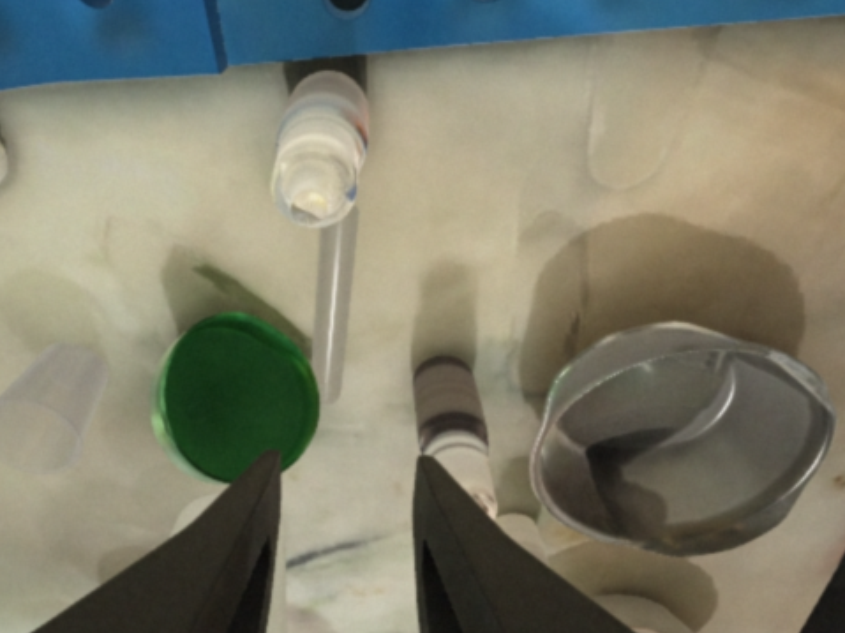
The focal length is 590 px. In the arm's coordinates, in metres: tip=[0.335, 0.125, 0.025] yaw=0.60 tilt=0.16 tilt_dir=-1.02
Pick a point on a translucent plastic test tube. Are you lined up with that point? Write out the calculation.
Translucent plastic test tube: pixel (323, 358)
Spot straight below the gripper: (355, 253)
Gap right in the picture ≈ -0.009 m
Gap up in the picture ≈ -0.034 m
Picture right, in the arm's axes = (cos(yaw), sin(yaw)) = (cos(0.60), sin(0.60)) = (0.825, 0.565)
Picture up, in the arm's axes = (-sin(yaw), cos(yaw)) = (-0.565, 0.825)
Move = gap right * picture right + gap up * picture up = -0.009 * (0.825, 0.565) + (-0.034) * (-0.565, 0.825) = (0.012, -0.033) m
New position = tip + move = (0.335, 0.125) + (0.012, -0.033) = (0.347, 0.092) m
Length of the move = sqrt(0.012^2 + (-0.033)^2) = 0.035 m
Lined up (within 0.02 m)? 0.035 >= 0.02, so no
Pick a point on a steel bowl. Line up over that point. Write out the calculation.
Steel bowl: pixel (646, 478)
Spot straight below the gripper: (355, 253)
Gap right in the picture ≈ 0.114 m
Gap up in the picture ≈ -0.088 m
Picture right, in the arm's axes = (cos(yaw), sin(yaw)) = (cos(0.60), sin(0.60)) = (0.825, 0.565)
Picture up, in the arm's axes = (-sin(yaw), cos(yaw)) = (-0.565, 0.825)
Move = gap right * picture right + gap up * picture up = 0.114 * (0.825, 0.565) + (-0.088) * (-0.565, 0.825) = (0.144, -0.008) m
New position = tip + move = (0.335, 0.125) + (0.144, -0.008) = (0.479, 0.117) m
Length of the move = sqrt(0.144^2 + (-0.008)^2) = 0.144 m
Lined up before moving (within 0.02 m)? 0.144 >= 0.02, so no
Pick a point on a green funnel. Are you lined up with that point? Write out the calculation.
Green funnel: pixel (230, 402)
Spot straight below the gripper: (355, 253)
Gap right in the picture ≈ -0.042 m
Gap up in the picture ≈ -0.060 m
Picture right, in the arm's axes = (cos(yaw), sin(yaw)) = (cos(0.60), sin(0.60)) = (0.825, 0.565)
Picture up, in the arm's axes = (-sin(yaw), cos(yaw)) = (-0.565, 0.825)
Move = gap right * picture right + gap up * picture up = -0.042 * (0.825, 0.565) + (-0.060) * (-0.565, 0.825) = (-0.001, -0.073) m
New position = tip + move = (0.335, 0.125) + (-0.001, -0.073) = (0.334, 0.052) m
Length of the move = sqrt((-0.001)^2 + (-0.073)^2) = 0.073 m
Lined up (within 0.02 m)? 0.073 >= 0.02, so no
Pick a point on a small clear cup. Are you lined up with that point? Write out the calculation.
Small clear cup: pixel (7, 427)
Spot straight below the gripper: (355, 253)
Gap right in the picture ≈ -0.112 m
Gap up in the picture ≈ -0.056 m
Picture right, in the arm's axes = (cos(yaw), sin(yaw)) = (cos(0.60), sin(0.60)) = (0.825, 0.565)
Picture up, in the arm's axes = (-sin(yaw), cos(yaw)) = (-0.565, 0.825)
Move = gap right * picture right + gap up * picture up = -0.112 * (0.825, 0.565) + (-0.056) * (-0.565, 0.825) = (-0.061, -0.109) m
New position = tip + move = (0.335, 0.125) + (-0.061, -0.109) = (0.274, 0.016) m
Length of the move = sqrt((-0.061)^2 + (-0.109)^2) = 0.125 m
Lined up (within 0.02 m)? 0.125 >= 0.02, so no
